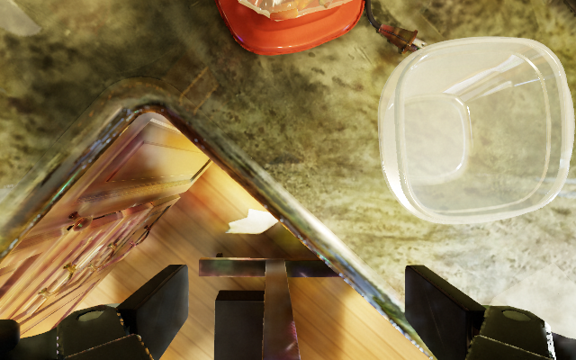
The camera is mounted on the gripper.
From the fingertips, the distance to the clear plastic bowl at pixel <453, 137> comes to 28.8 cm.
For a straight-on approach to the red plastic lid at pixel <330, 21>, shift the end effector 4.3 cm to the right and 20.9 cm up.
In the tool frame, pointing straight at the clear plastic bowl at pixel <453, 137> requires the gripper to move up.
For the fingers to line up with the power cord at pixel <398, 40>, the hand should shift 11.5 cm to the right.
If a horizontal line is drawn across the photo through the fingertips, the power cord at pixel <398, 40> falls above it.
